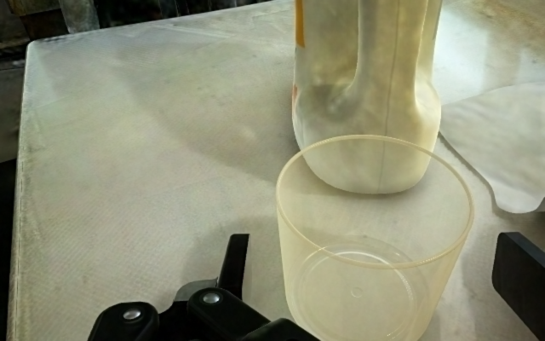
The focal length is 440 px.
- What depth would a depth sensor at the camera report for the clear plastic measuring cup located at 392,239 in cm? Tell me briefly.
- 19.8 centimeters, roughly.
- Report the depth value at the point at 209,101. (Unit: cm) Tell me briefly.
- Close to 31.2 centimeters.
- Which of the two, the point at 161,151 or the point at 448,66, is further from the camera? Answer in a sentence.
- It's the point at 448,66.
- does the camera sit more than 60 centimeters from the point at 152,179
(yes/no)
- No.
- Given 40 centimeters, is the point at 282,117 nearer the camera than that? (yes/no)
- Yes.
